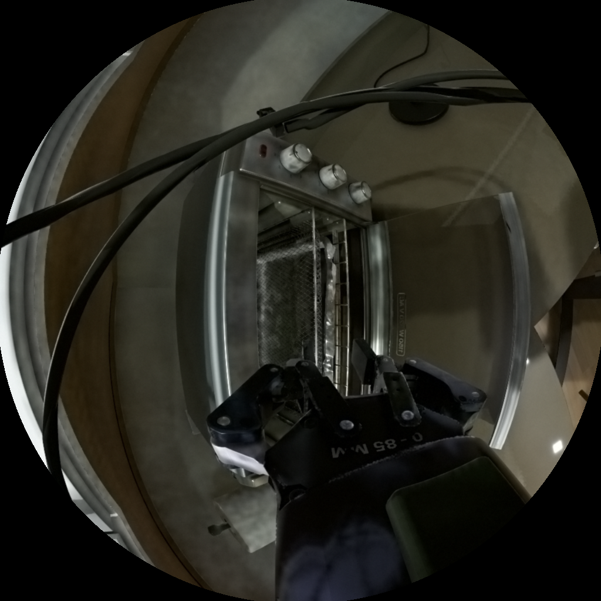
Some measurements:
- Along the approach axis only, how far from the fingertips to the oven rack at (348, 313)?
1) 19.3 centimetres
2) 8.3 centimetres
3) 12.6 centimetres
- 3) 12.6 centimetres
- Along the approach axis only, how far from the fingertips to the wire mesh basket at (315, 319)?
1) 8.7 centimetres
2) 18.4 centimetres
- 1) 8.7 centimetres
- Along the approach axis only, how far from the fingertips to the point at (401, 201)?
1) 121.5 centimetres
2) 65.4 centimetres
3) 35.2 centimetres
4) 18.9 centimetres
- 4) 18.9 centimetres
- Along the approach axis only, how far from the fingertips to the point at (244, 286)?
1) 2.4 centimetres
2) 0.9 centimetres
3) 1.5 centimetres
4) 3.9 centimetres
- 4) 3.9 centimetres
